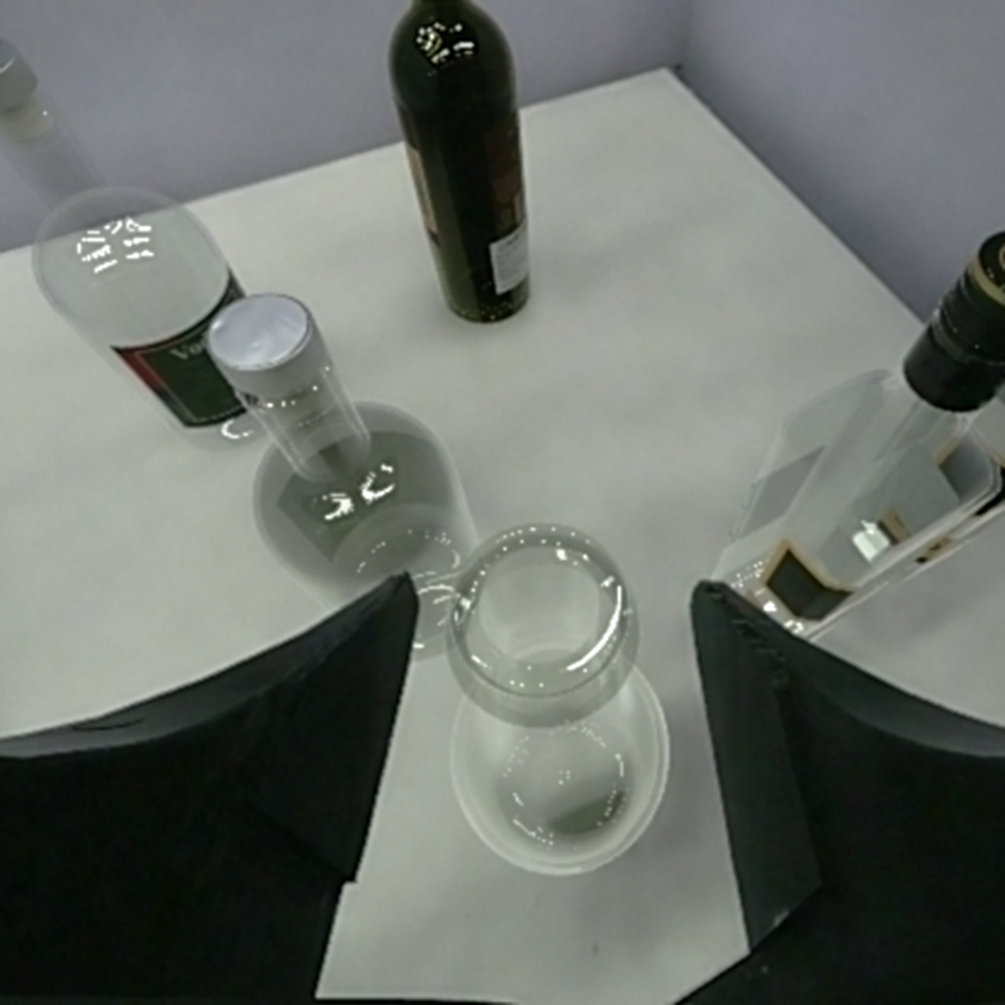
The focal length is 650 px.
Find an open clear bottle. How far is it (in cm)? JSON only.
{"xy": [553, 721], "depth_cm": 10.2}
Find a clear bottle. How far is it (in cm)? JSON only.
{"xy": [108, 288], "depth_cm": 33.8}
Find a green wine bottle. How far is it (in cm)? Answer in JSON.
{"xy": [436, 81], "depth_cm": 35.7}
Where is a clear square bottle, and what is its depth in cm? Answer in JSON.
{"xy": [852, 526], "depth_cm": 23.3}
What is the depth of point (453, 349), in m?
0.514
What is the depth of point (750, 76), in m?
0.649
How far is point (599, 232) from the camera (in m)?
0.580
